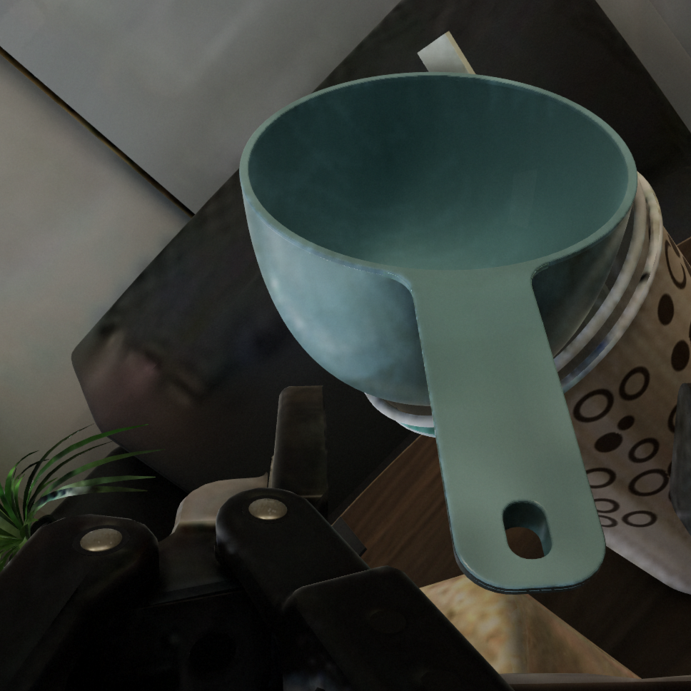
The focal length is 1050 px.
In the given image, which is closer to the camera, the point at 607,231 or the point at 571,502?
the point at 571,502

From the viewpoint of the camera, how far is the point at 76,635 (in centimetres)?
10.1

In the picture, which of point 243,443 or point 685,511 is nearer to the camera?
point 685,511

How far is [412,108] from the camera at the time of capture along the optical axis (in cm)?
28.0

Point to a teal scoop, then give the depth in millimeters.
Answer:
(422,268), 295 millimeters

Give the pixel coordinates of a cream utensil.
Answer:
[441,59]

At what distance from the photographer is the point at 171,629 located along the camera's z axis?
11.3cm

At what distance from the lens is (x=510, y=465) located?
173mm

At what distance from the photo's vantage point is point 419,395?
23.9cm

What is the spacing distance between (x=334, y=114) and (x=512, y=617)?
140mm

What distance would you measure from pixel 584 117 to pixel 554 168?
0.018 metres

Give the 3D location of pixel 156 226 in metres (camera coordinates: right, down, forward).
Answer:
(-0.313, -0.197, 1.727)

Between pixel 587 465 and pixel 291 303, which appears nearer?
pixel 291 303

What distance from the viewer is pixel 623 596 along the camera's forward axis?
32.9 cm

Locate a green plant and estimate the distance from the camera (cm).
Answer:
[3,531], 149.2 cm

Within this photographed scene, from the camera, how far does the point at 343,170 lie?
284mm

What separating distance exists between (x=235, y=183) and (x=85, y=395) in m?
0.393

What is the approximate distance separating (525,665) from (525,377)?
0.166 ft

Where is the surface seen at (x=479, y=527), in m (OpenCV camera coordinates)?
(0.021, 0.028, 0.165)

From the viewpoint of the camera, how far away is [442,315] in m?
0.198
